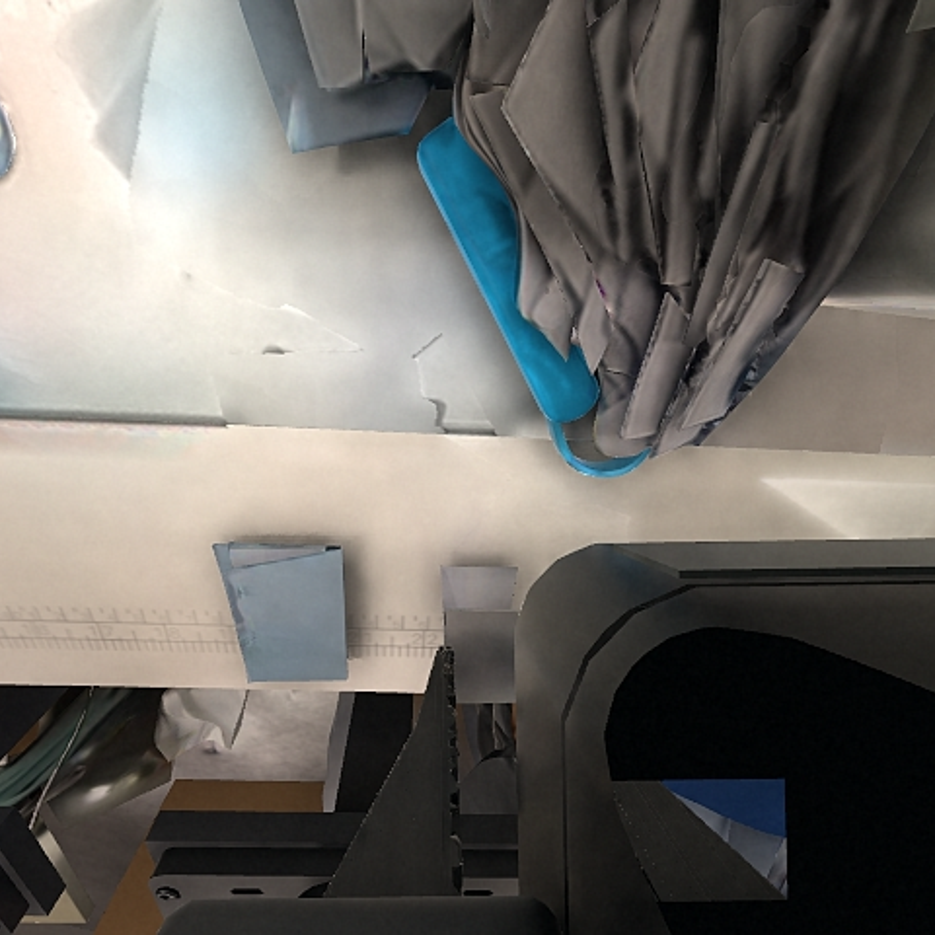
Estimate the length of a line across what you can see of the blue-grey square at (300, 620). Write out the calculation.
Real size ≈ 4.0 cm
Opposite edges: (237, 631), (344, 613)
Size in the image = √((344 − 237)² + (631 − 613)²) = 109 px
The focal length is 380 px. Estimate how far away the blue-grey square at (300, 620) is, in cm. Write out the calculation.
Distance = focal length × real size / size in the image = 380 × 4.0 / 109 = 13.9 cm
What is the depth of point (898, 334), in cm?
11.1
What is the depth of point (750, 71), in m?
0.063
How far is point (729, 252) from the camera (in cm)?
7.5
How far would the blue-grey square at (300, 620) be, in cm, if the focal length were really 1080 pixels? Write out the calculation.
Distance = focal length × real size / size in the image = 1080 × 4.0 / 109 = 39.6 cm
